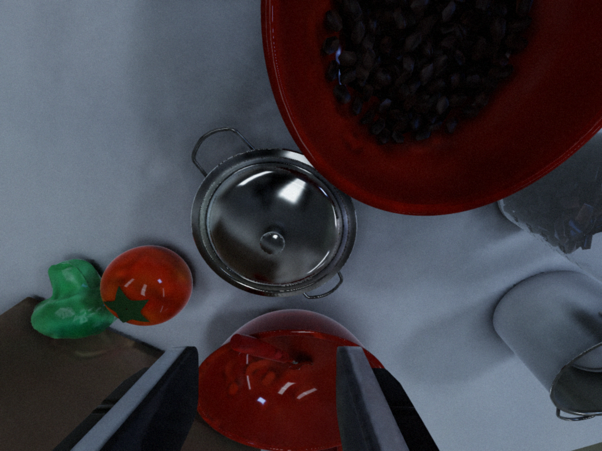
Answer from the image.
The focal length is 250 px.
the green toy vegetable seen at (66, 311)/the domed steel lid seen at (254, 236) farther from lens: the green toy vegetable
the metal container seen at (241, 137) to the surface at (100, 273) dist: 18.4 cm
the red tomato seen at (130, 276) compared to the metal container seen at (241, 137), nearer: the metal container
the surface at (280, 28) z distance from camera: 10.3 cm
